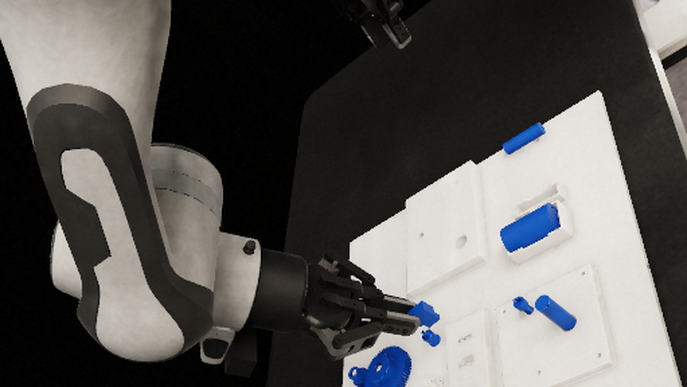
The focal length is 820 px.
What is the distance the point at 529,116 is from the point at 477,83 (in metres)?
0.138

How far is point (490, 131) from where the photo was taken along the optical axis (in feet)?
3.357

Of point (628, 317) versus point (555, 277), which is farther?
point (555, 277)

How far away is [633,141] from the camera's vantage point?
83.3 cm

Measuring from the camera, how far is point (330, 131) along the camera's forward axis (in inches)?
53.06

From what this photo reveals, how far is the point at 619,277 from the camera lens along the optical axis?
29.29 inches

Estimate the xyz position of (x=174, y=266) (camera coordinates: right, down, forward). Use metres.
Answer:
(-0.120, 0.052, 0.578)

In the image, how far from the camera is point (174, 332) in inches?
23.27

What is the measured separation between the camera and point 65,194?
0.506 metres

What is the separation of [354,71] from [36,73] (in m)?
0.964

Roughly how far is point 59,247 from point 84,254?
15.7 cm

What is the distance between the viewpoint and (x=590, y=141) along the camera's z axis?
87.0 cm

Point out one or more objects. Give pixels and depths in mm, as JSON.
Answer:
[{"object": "large blue cylinder", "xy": [515, 233], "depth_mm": 829}, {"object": "thin blue rod", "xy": [508, 148], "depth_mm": 946}]

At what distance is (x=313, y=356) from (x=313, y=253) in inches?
7.27

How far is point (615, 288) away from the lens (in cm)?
74.1

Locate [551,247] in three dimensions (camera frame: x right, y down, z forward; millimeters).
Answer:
(210, 55, 823)

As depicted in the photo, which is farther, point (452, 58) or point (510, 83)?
point (452, 58)

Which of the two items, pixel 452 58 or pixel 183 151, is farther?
pixel 452 58
